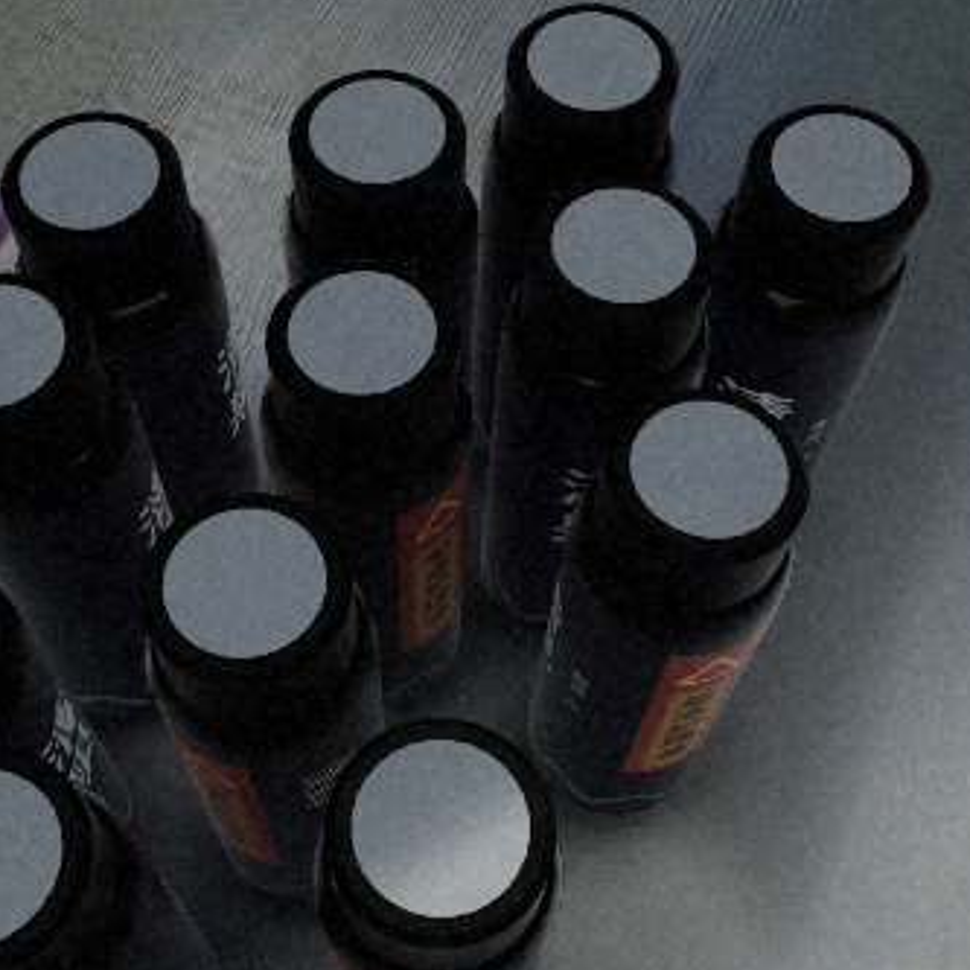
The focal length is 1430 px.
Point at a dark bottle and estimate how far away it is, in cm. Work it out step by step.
Position in the image: (412, 959)
Opposite edges: (314, 900), (562, 900)
Size in the image = 562 − 314 = 248 px
True size ≈ 3.2 cm
Depth = focal length × true size / size in the image = 1430 × 3.2 / 248 = 18.5 cm
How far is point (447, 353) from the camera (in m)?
0.199
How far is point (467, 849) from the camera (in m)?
0.166
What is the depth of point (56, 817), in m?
0.168
